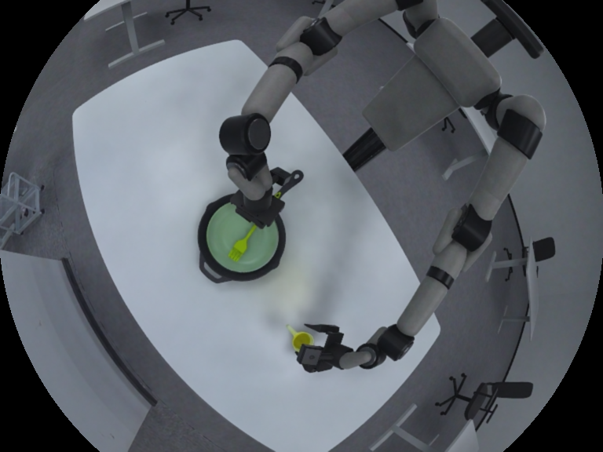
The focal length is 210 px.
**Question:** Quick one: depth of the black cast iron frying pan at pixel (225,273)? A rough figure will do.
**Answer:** 18 in

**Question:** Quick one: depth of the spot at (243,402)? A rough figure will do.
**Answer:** 16 in

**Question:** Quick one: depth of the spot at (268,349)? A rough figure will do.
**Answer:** 19 in

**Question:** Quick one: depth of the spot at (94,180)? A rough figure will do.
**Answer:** 15 in

